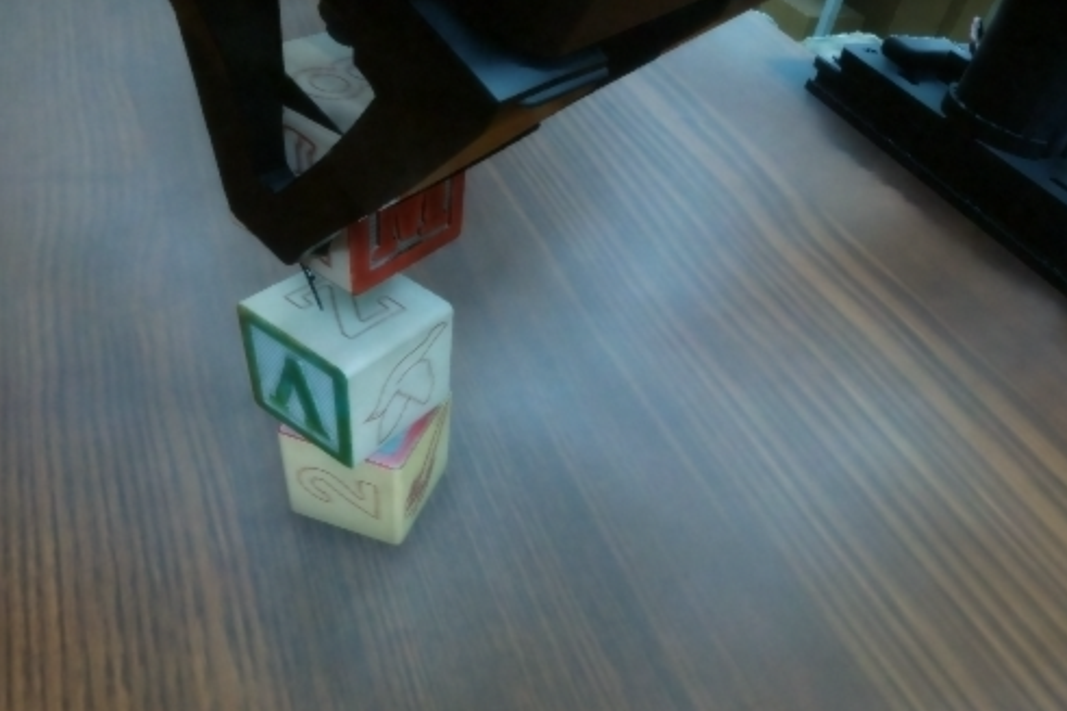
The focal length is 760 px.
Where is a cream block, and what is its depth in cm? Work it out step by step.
Location: (324, 488)
Opposite edges: (289, 495), (447, 460)
Span in the image = sqrt((447 - 289)^2 + (495 - 460)^2) = 162 px
Actual span: about 3.9 cm
Depth = focal length * actual span / span in the image = 760 * 3.9 / 162 = 18.3 cm
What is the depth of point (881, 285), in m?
0.33
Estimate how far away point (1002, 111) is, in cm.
36.6
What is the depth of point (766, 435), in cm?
24.7
